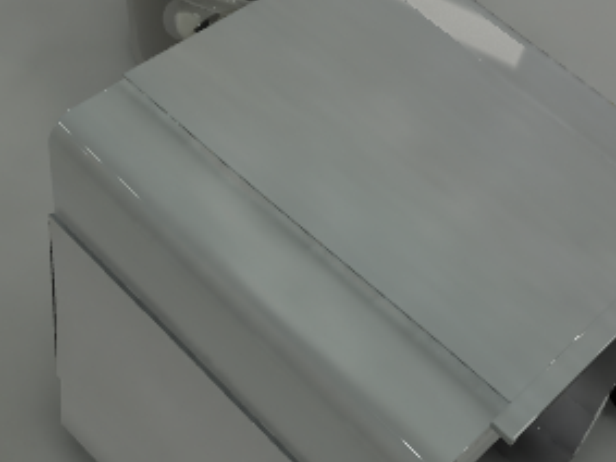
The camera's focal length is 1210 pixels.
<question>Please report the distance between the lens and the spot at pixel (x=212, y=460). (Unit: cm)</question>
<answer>29.9</answer>
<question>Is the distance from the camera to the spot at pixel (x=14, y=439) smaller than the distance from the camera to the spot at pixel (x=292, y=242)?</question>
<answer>no</answer>
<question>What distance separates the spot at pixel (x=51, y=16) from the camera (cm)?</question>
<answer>48.4</answer>
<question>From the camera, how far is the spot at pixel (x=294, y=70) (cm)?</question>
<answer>28.6</answer>
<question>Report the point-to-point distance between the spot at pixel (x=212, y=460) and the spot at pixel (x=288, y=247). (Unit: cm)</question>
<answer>7.0</answer>
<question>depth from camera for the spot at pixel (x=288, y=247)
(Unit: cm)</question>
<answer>25.7</answer>
